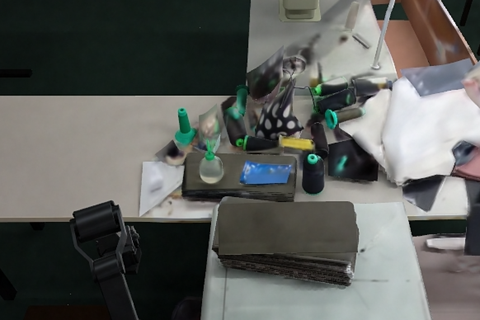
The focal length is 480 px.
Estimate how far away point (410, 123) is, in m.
1.501
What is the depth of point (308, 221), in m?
1.144
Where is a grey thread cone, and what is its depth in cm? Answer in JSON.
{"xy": [373, 84], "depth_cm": 166.4}
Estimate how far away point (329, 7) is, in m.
2.088
